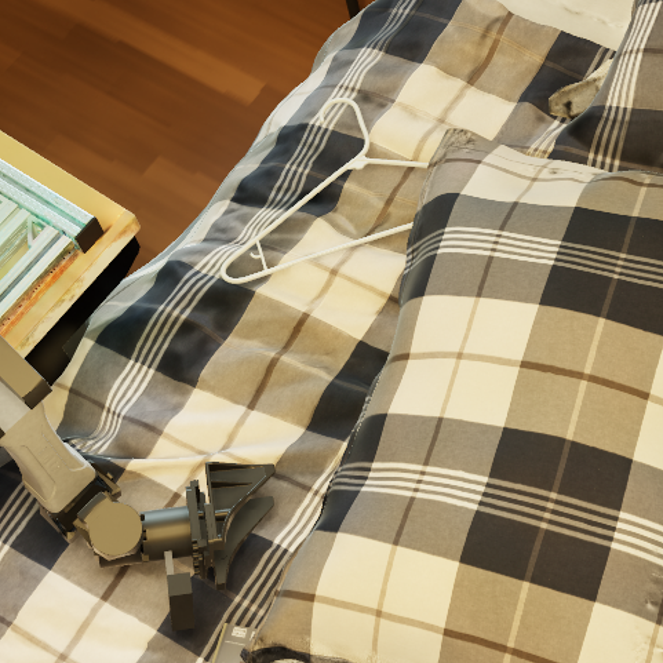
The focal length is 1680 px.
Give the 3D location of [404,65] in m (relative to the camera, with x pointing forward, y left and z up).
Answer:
(2.320, -0.101, 0.369)

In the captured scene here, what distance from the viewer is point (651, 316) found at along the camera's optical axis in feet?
6.247

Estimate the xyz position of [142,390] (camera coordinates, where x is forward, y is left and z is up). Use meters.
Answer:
(2.152, 0.238, -0.074)

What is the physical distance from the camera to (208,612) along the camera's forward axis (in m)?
1.995

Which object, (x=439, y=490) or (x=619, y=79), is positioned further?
(x=619, y=79)

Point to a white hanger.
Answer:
[359,164]

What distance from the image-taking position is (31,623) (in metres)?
2.019

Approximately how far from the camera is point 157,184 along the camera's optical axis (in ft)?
10.108

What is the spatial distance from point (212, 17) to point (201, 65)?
0.383 feet

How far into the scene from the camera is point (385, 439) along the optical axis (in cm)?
193.5

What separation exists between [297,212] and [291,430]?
0.315 meters

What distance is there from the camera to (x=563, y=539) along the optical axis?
1.817m

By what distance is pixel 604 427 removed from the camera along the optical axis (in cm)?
185.3

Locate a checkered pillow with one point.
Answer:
(451, 529)

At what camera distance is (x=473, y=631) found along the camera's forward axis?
1828 millimetres

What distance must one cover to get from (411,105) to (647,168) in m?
0.341

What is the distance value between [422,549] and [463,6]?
0.848 meters
